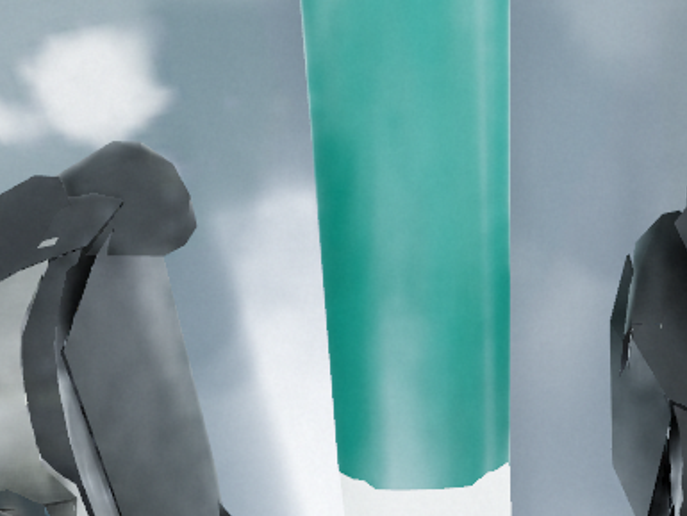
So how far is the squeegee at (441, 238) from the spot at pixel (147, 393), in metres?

0.033m

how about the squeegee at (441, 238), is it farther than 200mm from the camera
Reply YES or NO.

NO

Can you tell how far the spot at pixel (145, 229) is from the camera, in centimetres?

9.7cm

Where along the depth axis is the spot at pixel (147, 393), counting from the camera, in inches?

4.2in

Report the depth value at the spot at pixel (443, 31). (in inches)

4.1in

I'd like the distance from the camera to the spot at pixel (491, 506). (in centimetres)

12.7cm

